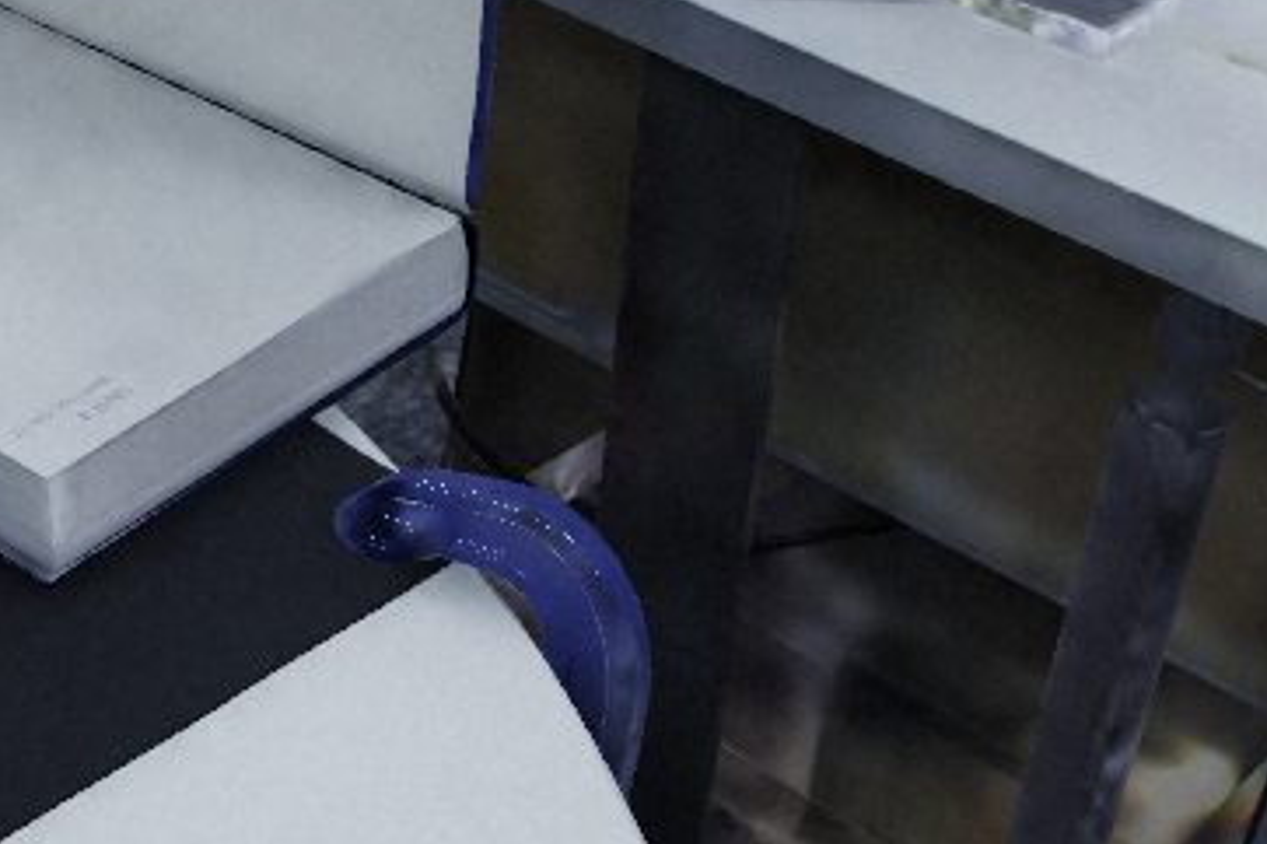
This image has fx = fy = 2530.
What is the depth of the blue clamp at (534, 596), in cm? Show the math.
Real span: about 9.1 cm
Edge pixels: (399, 473), (646, 699)
Apparent span = sqrt((646 - 399)^2 + (699 - 473)^2) = 335 px
Distance from the camera = focal length * real span / apparent span = 2530 * 9.1 / 335 = 68.7 cm
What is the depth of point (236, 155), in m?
0.798
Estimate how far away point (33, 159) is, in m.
0.792
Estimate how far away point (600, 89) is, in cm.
118.7
